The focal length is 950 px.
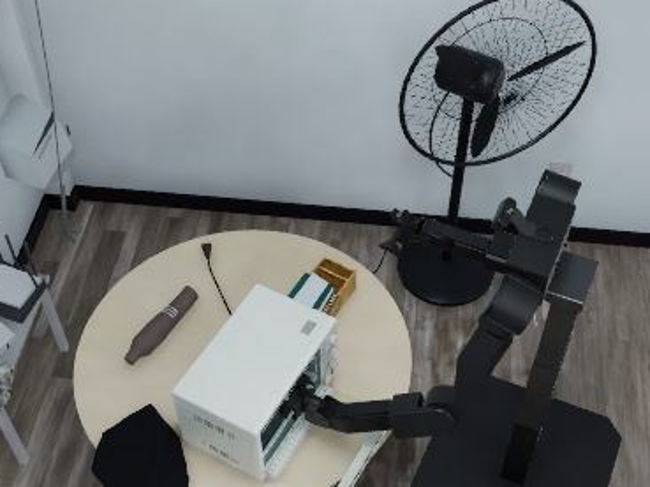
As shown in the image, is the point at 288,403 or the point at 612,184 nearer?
the point at 288,403

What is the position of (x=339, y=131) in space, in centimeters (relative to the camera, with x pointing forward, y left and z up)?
(386.7, -5.7, 45.1)

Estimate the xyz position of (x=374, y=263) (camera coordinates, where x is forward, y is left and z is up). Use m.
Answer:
(4.093, -0.212, -0.087)

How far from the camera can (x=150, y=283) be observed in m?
3.079

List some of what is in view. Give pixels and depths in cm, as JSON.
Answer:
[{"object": "dark brown container", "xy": [159, 334], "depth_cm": 288.7}, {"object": "standing fan", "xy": [460, 67], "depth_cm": 313.0}, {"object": "black cloth", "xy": [131, 468], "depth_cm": 261.8}]

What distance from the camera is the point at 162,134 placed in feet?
13.133

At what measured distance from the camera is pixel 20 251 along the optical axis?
13.261 ft

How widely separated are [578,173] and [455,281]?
66.6 centimetres

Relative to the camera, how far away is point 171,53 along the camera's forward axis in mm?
3677

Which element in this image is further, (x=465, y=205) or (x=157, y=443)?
(x=465, y=205)

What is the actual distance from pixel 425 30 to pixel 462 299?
44.09 inches

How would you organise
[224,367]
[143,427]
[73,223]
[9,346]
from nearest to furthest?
[224,367] < [143,427] < [9,346] < [73,223]

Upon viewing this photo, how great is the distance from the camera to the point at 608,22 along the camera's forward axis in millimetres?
3328

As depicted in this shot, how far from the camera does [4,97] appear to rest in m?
3.788

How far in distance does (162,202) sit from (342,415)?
2033 mm

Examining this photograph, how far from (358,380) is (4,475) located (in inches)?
57.75

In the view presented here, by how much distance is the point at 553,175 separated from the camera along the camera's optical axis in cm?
251.5

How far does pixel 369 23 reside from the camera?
3461mm
